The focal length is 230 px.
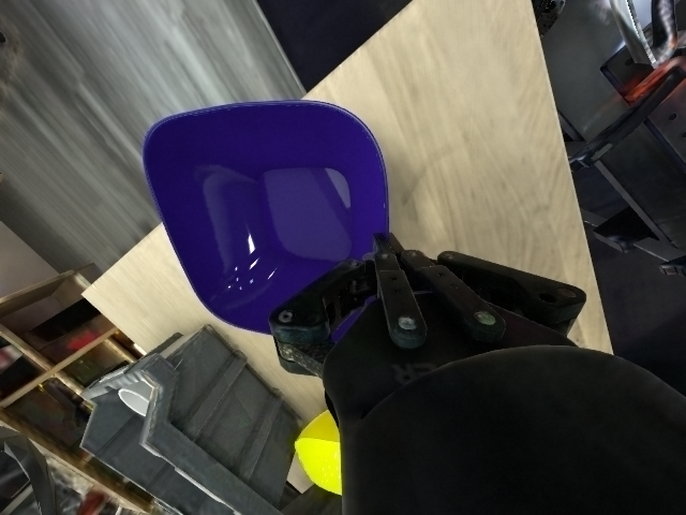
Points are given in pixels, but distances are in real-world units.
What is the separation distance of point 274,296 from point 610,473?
0.856 ft

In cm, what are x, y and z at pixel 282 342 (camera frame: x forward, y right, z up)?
(8.7, -2.3, -3.3)

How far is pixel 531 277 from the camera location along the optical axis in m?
0.10

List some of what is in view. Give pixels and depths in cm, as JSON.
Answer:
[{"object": "grey plastic bin", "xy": [207, 426], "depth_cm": 35.4}]

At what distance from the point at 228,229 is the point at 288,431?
44.5 cm

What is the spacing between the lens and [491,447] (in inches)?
1.19

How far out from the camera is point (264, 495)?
1.243 feet

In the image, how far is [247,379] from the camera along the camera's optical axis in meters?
0.44

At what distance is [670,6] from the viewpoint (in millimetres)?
185

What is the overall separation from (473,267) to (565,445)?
9.3 cm

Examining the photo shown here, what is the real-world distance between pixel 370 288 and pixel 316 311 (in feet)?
0.15

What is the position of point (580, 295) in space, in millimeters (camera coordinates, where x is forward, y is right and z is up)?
(88, 92, -15)

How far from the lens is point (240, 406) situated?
408 millimetres

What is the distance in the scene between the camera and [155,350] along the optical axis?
0.42 metres

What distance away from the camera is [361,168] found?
18.2 cm

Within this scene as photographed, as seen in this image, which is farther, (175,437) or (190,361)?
(190,361)

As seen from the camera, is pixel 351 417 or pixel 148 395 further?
pixel 148 395

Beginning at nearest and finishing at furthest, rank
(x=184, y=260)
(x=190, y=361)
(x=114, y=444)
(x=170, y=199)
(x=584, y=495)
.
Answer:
(x=584, y=495) → (x=170, y=199) → (x=184, y=260) → (x=190, y=361) → (x=114, y=444)
